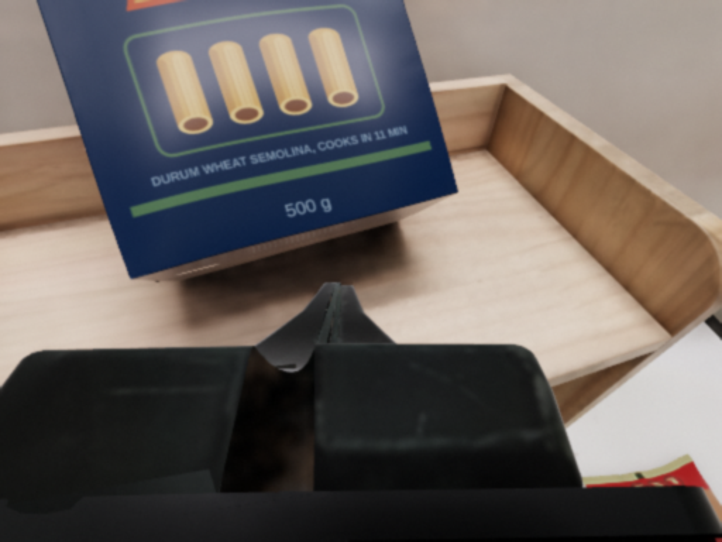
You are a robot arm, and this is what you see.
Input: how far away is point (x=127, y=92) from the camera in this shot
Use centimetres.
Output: approx. 14.0 centimetres
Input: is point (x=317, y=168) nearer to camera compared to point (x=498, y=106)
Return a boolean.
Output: true
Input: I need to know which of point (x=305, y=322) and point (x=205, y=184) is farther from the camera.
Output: point (x=205, y=184)
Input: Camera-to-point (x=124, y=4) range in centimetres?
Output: approx. 14.1 centimetres
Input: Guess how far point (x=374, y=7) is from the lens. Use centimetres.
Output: approx. 16.2 centimetres
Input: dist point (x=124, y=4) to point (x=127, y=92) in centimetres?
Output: approx. 3.4 centimetres
